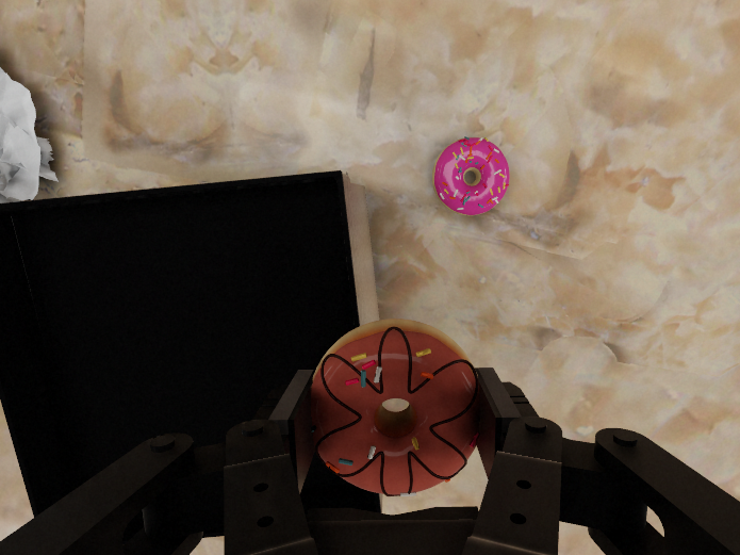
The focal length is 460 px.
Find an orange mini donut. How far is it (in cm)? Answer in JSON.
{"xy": [380, 375], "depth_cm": 13.0}
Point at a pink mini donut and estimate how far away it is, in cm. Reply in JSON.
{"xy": [465, 152], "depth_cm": 31.7}
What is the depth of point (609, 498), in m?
0.099
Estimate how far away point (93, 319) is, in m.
0.210
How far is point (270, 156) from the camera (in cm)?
33.9
